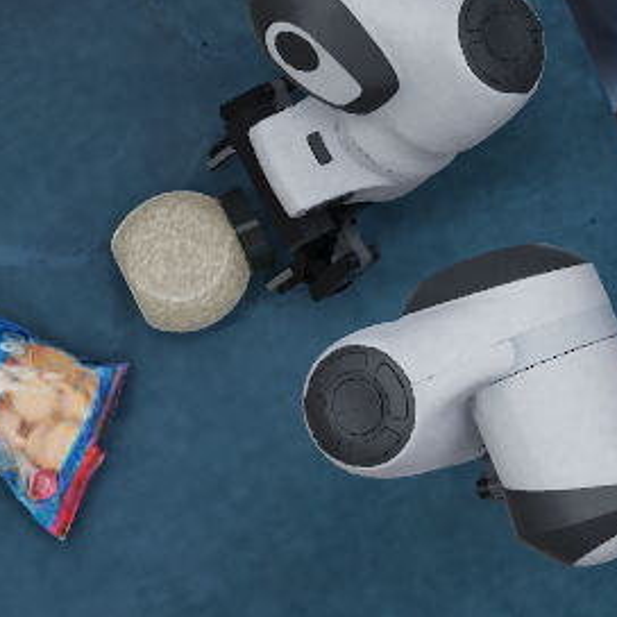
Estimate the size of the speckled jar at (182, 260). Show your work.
Actual size: about 9.1 cm
Edge pixels: (152, 199), (213, 321)
Size in the image = sqrt((213 - 152)^2 + (321 - 199)^2) = 136 px
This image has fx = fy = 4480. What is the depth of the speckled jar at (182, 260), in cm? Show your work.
Distance from the camera = focal length * actual size / size in the image = 4480 * 9.1 / 136 = 299.8 cm
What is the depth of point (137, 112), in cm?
305.8
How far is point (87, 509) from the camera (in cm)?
301.0
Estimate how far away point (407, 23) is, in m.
2.726
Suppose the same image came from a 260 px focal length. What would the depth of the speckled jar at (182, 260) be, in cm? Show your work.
Distance from the camera = focal length * actual size / size in the image = 260 * 9.1 / 136 = 17.4 cm
